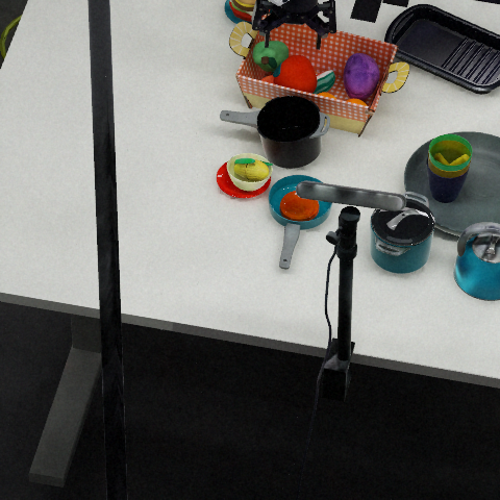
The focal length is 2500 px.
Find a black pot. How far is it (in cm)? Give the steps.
Position in the image: (286, 146)
Opposite edges: (262, 142), (300, 96)
Span in the image = √((300 − 262)² + (142 − 96)²) = 60 px
Actual span ≈ 11.3 cm
Depth = focal length × actual span / span in the image = 2500 × 11.3 / 60 = 470.8 cm
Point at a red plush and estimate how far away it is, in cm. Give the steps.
Position in the image: (296, 79)
Opposite edges: (278, 67), (316, 76)
Span in the image = √((316 − 278)² + (76 − 67)²) = 39 px
Actual span ≈ 7.2 cm
Depth = focal length × actual span / span in the image = 2500 × 7.2 / 39 = 461.5 cm
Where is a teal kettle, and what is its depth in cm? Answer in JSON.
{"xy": [468, 265], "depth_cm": 432.6}
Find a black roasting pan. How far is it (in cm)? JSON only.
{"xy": [481, 60], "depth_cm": 473.3}
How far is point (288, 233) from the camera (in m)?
4.39
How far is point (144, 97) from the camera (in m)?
4.62
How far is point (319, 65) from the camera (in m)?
4.67
